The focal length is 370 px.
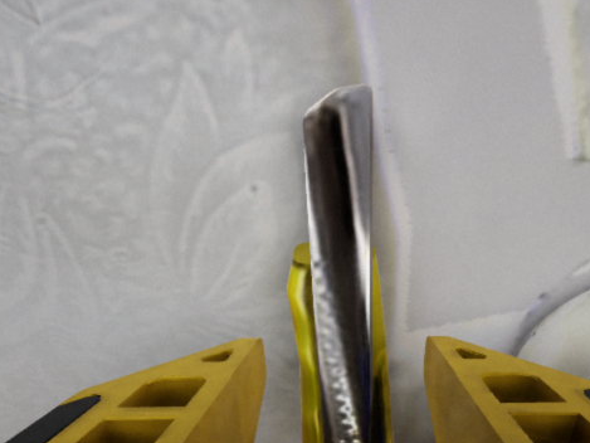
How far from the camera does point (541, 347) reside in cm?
9.5

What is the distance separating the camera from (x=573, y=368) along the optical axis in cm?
8.3

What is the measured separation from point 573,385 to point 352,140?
0.200 ft

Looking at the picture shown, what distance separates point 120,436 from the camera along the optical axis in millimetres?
65

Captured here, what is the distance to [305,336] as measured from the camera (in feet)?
0.317

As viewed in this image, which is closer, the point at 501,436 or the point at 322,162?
the point at 501,436

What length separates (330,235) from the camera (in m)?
0.083

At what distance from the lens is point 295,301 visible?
93mm

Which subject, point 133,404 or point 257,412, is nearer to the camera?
point 133,404

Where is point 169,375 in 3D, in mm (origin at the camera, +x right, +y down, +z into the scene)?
(-23, 29, 76)

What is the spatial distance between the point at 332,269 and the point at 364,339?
21mm

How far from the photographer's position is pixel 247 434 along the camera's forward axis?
0.280 ft

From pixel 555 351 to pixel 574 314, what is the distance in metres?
0.012

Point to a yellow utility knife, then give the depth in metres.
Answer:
(346,320), 0.091 metres

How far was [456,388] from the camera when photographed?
67 mm

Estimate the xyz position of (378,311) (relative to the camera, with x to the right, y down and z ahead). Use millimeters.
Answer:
(22, 23, 92)

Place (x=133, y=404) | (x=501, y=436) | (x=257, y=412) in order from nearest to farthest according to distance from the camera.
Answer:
(x=501, y=436)
(x=133, y=404)
(x=257, y=412)
